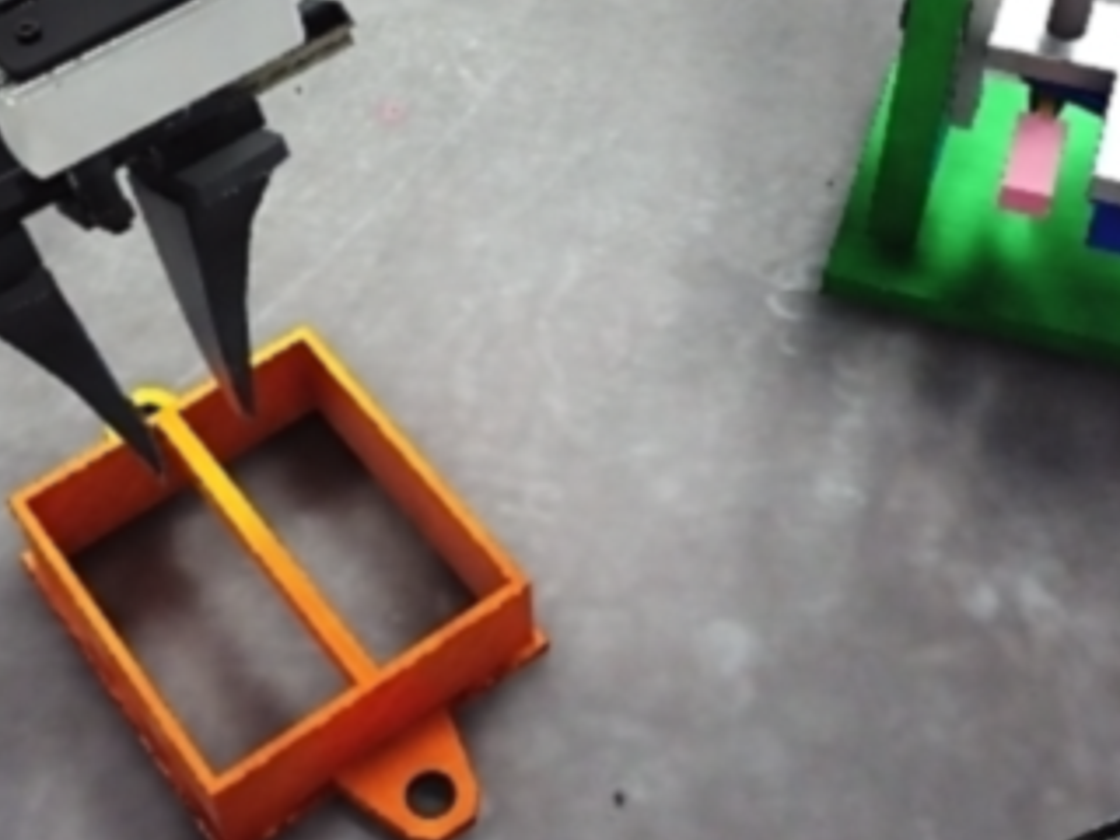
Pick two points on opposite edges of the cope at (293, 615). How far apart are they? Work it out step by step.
Actual size ≈ 11.1 cm
Opposite edges: (133, 724), (461, 503)
Size in the image = √((461 - 133)² + (724 - 503)²) = 396 px
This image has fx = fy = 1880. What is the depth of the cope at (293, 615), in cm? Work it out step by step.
Distance from the camera = focal length × actual size / size in the image = 1880 × 11.1 / 396 = 52.7 cm
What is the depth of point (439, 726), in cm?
51.9
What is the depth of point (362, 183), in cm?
65.3
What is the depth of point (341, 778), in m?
0.51
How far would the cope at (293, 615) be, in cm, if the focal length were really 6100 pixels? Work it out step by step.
Distance from the camera = focal length × actual size / size in the image = 6100 × 11.1 / 396 = 171.0 cm
